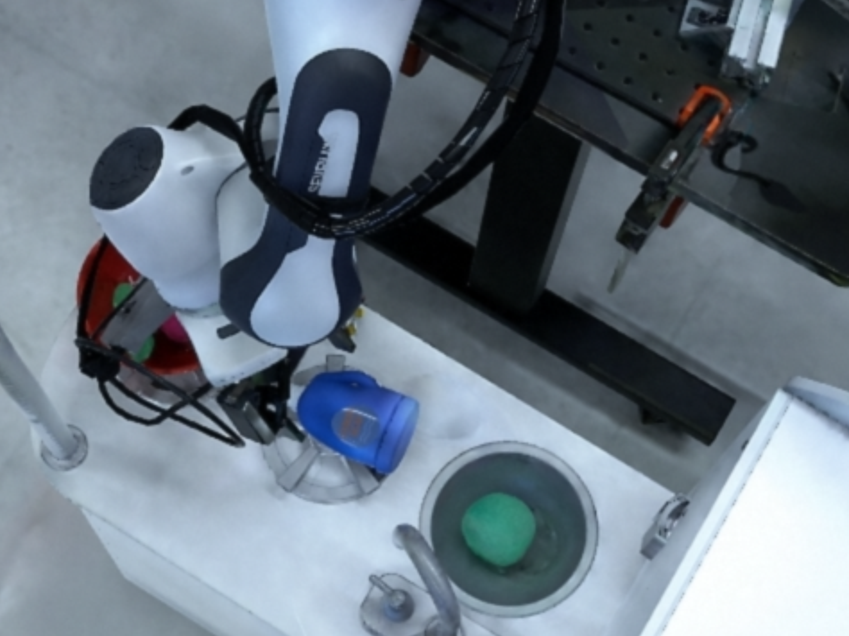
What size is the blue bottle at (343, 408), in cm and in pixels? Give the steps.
True span ≈ 10.7 cm
Edge pixels: (304, 389), (409, 442)
Span in the image = √((409 - 304)² + (442 - 389)²) = 118 px
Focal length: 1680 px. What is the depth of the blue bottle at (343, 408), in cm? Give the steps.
Distance from the camera = focal length · true span / span in the image = 1680 · 10.7 / 118 = 152.3 cm
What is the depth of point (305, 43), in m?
1.03
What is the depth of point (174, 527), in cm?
152.9
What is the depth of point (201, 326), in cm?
128.1
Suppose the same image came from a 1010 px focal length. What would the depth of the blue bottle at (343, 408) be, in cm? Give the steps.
Distance from the camera = focal length · true span / span in the image = 1010 · 10.7 / 118 = 91.6 cm
